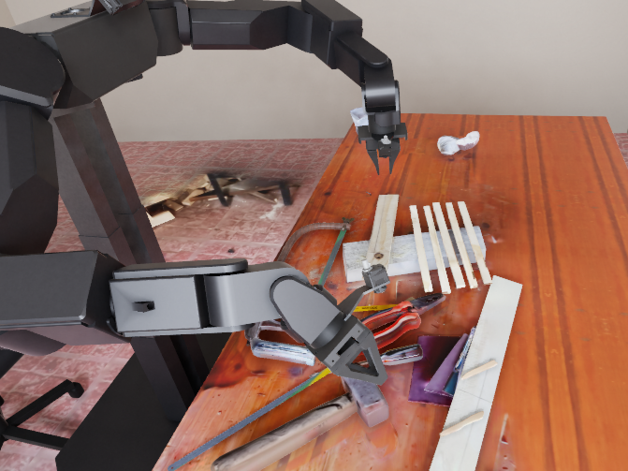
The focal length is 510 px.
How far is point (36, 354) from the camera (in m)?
0.62
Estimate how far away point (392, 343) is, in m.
0.88
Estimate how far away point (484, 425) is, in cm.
72.5
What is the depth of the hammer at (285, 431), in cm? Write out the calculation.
Actual span ~ 25.2 cm
Endpoints: (211, 464), (380, 391)
Span in the image = sqrt((380 - 211)**2 + (464 - 391)**2) = 184 px
Distance from the camera = focal length * actual span / span in the image = 510 * 25.2 / 184 = 69.8 cm
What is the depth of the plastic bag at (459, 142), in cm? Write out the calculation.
Actual span ~ 11.5 cm
Endpoints: (438, 146), (478, 140)
Span in the image = sqrt((478 - 438)**2 + (146 - 140)**2) = 40 px
Distance from the camera = focal length * actual span / span in the image = 510 * 11.5 / 40 = 146.6 cm
